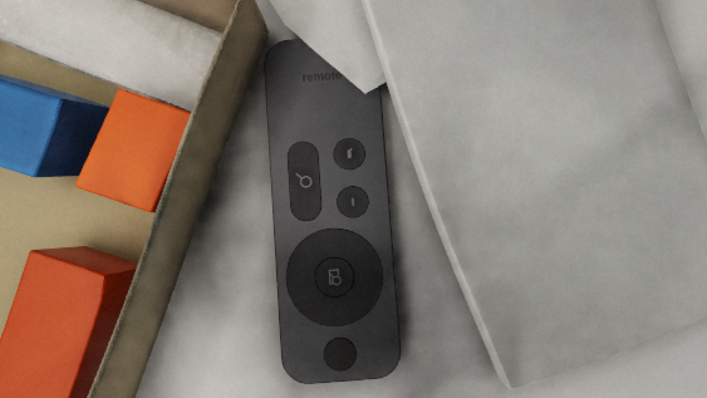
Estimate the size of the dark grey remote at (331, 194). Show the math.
Actual size ≈ 13.2 cm
Edges: (323, 58), (342, 381)
Size in the image = sqrt((342 - 323)^2 + (381 - 58)^2) = 324 px
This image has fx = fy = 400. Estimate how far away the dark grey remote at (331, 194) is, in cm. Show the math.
Depth = focal length * actual size / size in the image = 400 * 13.2 / 324 = 16.3 cm
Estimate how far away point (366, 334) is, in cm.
16.0
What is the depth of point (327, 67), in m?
0.167
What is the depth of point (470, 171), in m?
0.159
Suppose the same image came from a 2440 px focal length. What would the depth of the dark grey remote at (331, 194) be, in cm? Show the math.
Depth = focal length * actual size / size in the image = 2440 * 13.2 / 324 = 99.4 cm
